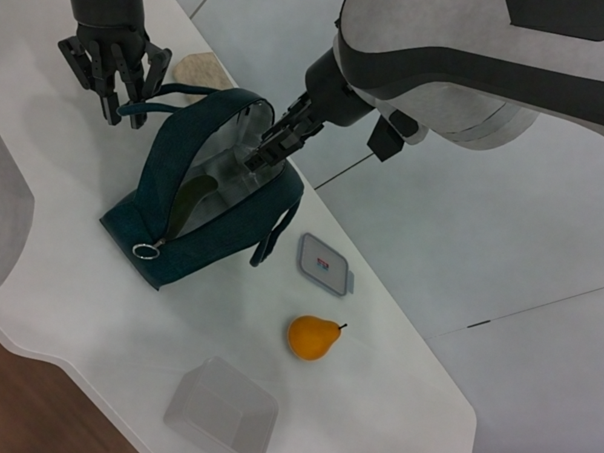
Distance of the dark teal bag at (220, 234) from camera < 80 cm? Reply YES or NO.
YES
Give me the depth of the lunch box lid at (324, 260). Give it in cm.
Around 89.6 cm
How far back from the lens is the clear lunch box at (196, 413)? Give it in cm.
Around 60.0 cm
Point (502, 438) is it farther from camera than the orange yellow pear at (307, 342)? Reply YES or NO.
YES
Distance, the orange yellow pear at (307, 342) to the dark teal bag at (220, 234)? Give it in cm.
Around 26.9 cm
